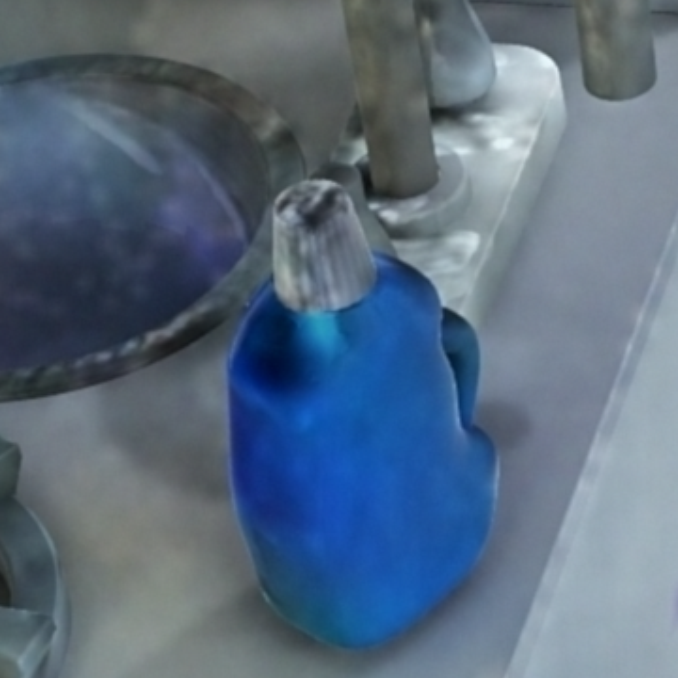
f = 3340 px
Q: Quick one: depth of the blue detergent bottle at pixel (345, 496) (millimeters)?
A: 816mm
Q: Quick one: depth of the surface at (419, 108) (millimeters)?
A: 943mm
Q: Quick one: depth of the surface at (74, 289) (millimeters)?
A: 1081mm
